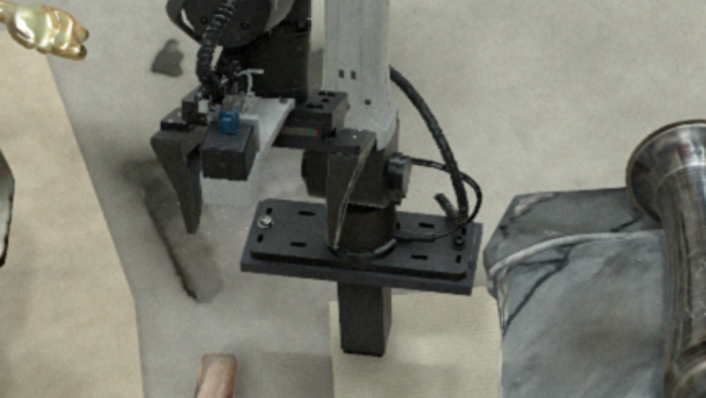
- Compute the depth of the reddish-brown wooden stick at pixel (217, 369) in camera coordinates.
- The reddish-brown wooden stick at pixel (217, 369) sits about 5.6 feet away.
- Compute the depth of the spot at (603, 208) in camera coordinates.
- The spot at (603, 208) sits about 5.1 feet away.
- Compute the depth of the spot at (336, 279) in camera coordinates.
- The spot at (336, 279) sits about 5.5 feet away.
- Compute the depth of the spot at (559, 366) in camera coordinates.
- The spot at (559, 366) sits about 4.6 feet away.
